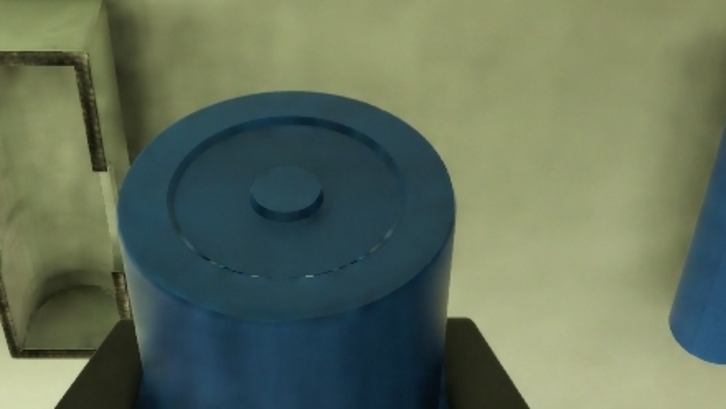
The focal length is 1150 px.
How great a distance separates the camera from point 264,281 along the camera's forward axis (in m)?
0.101

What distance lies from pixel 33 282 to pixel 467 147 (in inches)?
2.64

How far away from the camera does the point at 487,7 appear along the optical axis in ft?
0.469

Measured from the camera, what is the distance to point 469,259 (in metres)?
0.174

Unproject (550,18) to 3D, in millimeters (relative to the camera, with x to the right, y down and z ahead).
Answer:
(23, -23, 144)

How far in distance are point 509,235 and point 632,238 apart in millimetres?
18

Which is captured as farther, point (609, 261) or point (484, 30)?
point (609, 261)

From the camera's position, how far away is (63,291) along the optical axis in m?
0.174

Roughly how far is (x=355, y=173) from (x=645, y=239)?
7.4 cm

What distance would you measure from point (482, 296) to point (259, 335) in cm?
8.5

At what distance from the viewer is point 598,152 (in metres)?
0.160

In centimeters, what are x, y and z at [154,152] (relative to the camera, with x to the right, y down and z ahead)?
(-2.1, -0.5, 11.3)

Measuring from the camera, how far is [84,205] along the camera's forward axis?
16.3 centimetres

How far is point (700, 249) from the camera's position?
0.527ft

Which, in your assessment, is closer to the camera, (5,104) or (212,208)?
(212,208)

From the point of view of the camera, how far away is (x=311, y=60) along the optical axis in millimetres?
148

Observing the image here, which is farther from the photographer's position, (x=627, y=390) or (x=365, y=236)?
(x=627, y=390)

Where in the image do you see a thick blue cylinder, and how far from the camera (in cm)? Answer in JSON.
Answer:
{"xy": [329, 327], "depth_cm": 9.9}
